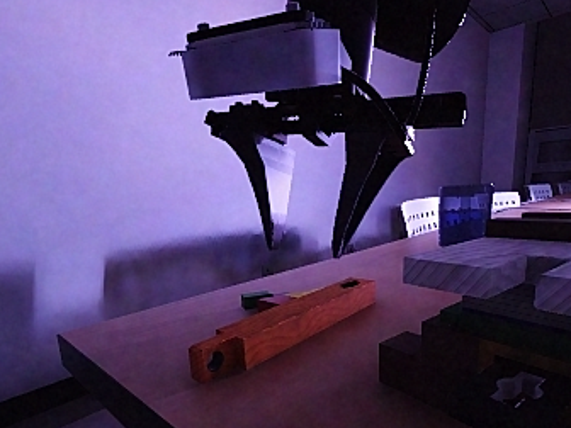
the surface at x=371, y=277 vs the beam at pixel x=274, y=333 farther	surface at x=371, y=277
lens-to-surface at x=7, y=267 distance (meters)	1.32
closer to camera (the surface at x=254, y=357 vs the surface at x=29, y=38)	surface at x=254, y=357
dist the surface at x=7, y=267 to the beam at pixel x=274, y=333 (meters)	1.54
